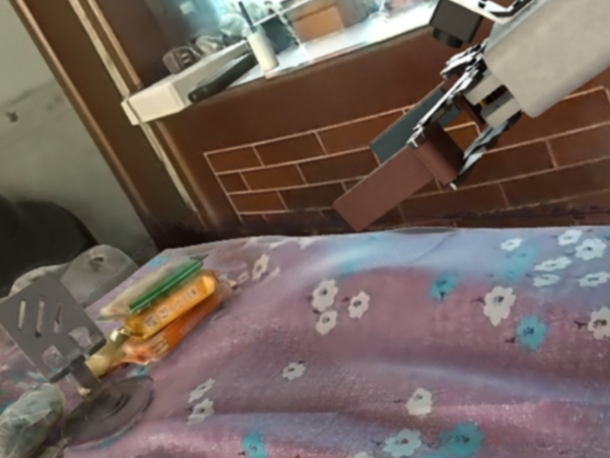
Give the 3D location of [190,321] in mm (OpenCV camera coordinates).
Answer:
(-106, 85, 676)

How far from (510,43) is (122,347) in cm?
47.9

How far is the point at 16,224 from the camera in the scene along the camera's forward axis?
5.566 ft

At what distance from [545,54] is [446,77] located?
4.26 inches

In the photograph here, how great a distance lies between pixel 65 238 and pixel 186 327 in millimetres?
1185

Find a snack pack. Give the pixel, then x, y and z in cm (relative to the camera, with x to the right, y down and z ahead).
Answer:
(181,330), at (-11.3, 9.3, 66.9)

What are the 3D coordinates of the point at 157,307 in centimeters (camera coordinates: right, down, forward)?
(-13.4, 7.1, 66.5)

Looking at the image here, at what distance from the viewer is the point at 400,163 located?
36.6cm

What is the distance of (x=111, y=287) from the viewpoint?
4.966ft

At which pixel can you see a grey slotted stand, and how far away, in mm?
(114,416), 595 mm

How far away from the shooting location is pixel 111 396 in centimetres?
63.3

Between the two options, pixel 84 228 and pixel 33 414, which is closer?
pixel 33 414

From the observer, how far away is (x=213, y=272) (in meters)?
0.683

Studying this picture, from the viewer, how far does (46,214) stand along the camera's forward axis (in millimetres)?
1766

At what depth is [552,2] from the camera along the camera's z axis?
1.058 feet

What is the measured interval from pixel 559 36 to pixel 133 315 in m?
0.456

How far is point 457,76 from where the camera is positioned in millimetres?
431

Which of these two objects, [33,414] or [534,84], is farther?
[33,414]

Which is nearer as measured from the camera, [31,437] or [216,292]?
[31,437]
